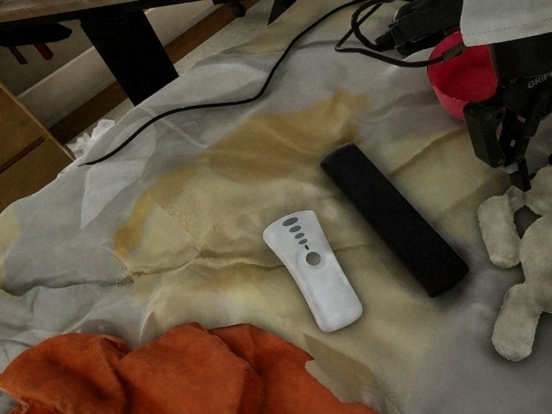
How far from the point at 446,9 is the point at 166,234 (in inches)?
15.49

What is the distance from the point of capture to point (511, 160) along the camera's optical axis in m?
0.49

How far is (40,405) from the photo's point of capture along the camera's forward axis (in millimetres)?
511

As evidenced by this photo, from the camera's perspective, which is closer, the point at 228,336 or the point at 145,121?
the point at 228,336

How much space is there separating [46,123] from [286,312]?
1.80 metres

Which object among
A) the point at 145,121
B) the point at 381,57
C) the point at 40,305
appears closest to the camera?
the point at 381,57

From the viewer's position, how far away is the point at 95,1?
2.917ft

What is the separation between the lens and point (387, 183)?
603mm

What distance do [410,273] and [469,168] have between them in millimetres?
131

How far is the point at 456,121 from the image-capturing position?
61.9 cm

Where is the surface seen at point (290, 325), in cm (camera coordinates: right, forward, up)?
(1.4, 54.5, -11.9)

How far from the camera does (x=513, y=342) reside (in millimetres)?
476

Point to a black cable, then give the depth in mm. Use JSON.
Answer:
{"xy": [354, 2], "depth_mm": 813}

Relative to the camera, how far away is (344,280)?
0.54 m

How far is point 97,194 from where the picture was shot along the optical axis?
699 mm

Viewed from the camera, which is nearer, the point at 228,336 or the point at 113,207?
the point at 228,336

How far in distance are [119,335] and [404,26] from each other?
424mm

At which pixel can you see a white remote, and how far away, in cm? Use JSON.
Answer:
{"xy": [316, 261], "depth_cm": 54.8}

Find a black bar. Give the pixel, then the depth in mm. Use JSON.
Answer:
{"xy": [377, 205], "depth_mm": 594}

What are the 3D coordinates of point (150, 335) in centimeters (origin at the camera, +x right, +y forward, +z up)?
(-13.0, 56.3, -13.3)
